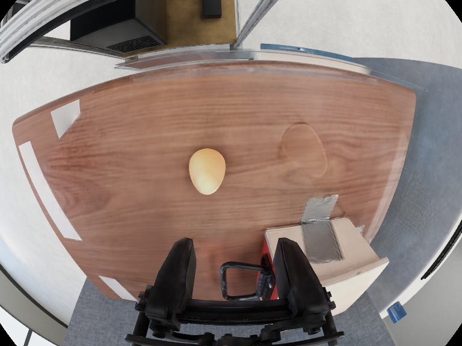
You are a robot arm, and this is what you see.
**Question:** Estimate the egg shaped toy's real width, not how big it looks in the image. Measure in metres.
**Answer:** 0.030 m

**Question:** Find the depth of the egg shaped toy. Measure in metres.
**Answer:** 0.145 m

